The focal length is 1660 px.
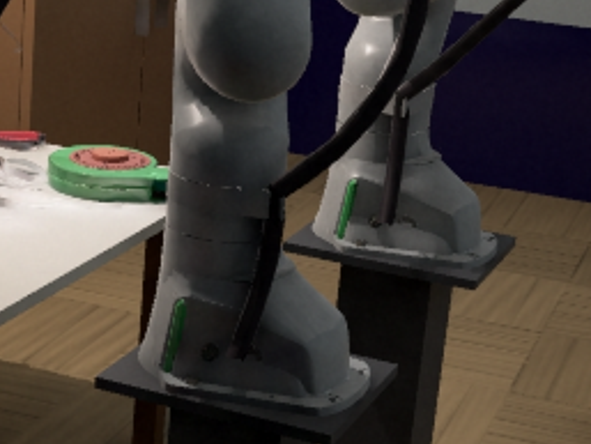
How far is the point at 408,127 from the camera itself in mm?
1965

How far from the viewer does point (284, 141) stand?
154.8 cm

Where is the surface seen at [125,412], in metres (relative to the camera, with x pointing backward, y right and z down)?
(-2.459, -0.253, 0.284)

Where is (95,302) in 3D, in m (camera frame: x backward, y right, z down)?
(-2.894, -0.350, 0.141)

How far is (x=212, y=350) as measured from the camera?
5.034ft

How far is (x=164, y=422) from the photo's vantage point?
7.685ft

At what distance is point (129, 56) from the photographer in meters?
3.160

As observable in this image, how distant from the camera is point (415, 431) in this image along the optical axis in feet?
6.798

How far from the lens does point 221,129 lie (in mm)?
1518

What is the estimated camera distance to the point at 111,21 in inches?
119.82

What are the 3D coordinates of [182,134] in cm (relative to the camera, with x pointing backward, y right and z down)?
(-153.2, -10.4, -8.1)

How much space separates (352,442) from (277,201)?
65.3 centimetres

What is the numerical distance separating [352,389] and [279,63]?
1.099ft

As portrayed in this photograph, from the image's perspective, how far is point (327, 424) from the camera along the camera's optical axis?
1506mm

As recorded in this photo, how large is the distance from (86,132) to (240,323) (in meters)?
1.560
